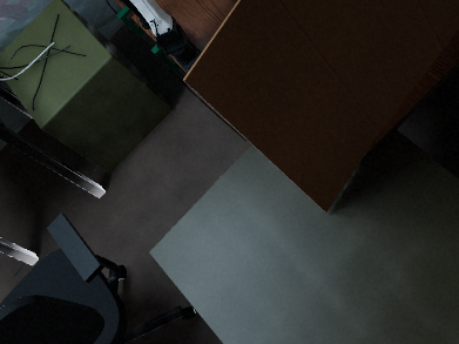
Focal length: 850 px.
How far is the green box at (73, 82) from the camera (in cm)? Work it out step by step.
Actual size ≈ 67.3 cm
Endpoints: (22, 31), (136, 145)
Apparent size = √((136 − 22)² + (145 − 31)²) = 161 px
Depth = focal length × actual size ÷ apparent size = 850 × 67.3 ÷ 161 = 355.3 cm
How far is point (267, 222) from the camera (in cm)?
238.8
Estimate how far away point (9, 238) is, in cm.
376.7
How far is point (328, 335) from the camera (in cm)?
217.3
